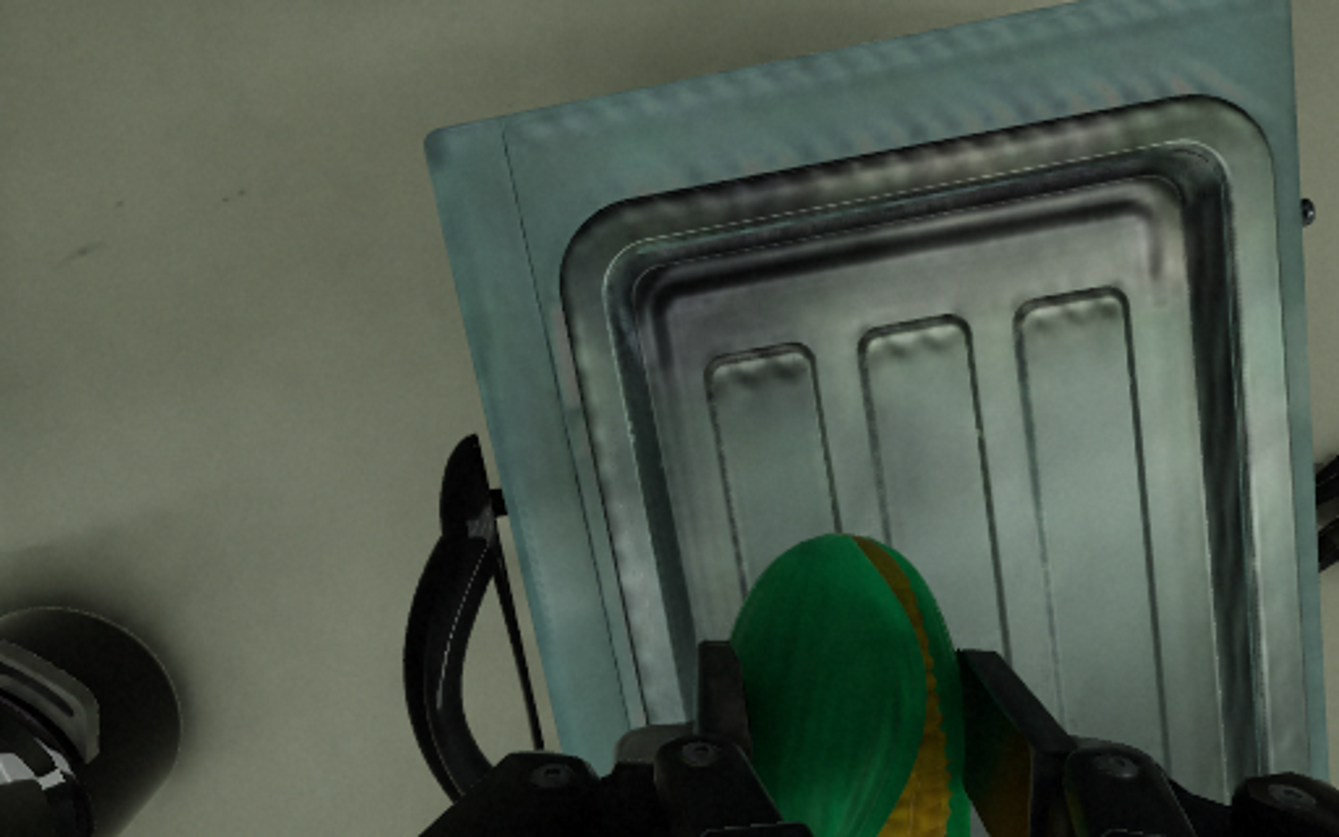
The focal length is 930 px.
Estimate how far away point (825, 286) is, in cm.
20.6
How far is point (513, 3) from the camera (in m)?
0.379
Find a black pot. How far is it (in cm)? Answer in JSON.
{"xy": [64, 683], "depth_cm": 34.7}
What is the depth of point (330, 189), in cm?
39.2
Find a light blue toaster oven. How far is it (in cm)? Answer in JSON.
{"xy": [511, 255], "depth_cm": 19.8}
